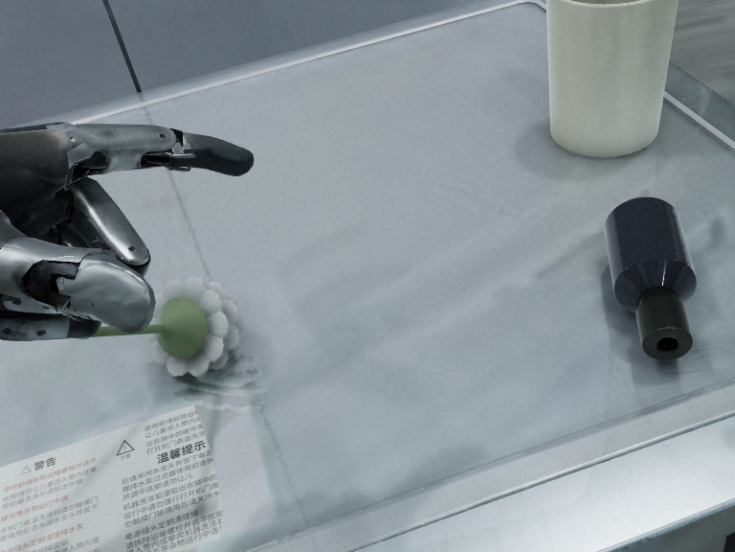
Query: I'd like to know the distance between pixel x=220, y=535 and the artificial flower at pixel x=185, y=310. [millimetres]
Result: About 119 mm.
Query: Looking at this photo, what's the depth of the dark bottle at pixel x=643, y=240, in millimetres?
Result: About 413 mm.
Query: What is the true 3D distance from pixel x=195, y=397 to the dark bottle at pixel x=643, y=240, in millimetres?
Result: About 259 mm.
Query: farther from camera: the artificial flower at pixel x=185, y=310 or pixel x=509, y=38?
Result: Pixel x=509, y=38.
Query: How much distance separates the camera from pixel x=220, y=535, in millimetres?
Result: About 364 mm.
